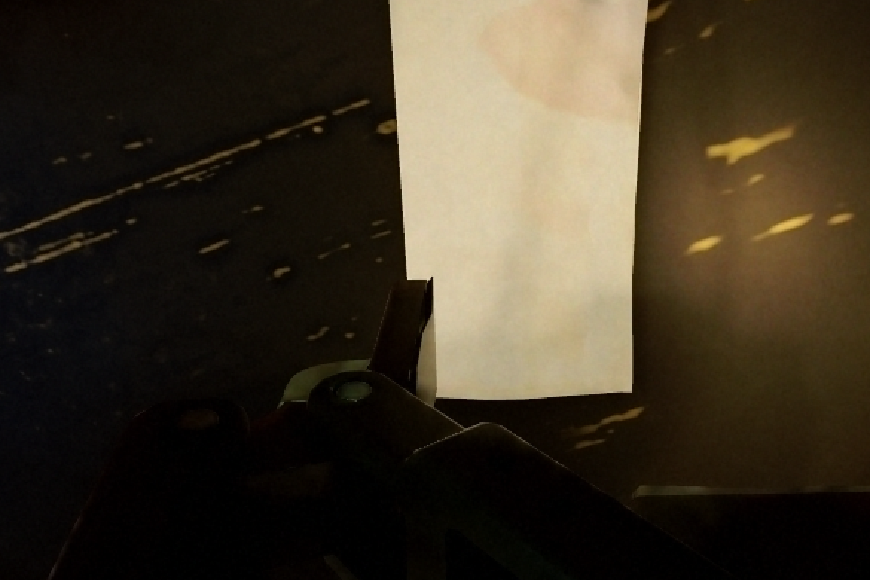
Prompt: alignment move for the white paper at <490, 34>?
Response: Left by 3.3 cm, then up by 3.4 cm.

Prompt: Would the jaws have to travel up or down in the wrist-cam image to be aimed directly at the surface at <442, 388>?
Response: Down.

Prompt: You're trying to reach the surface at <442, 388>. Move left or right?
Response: Left.

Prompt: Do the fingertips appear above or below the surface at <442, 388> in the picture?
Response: Above.

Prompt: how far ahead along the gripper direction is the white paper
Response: 13.7 cm.

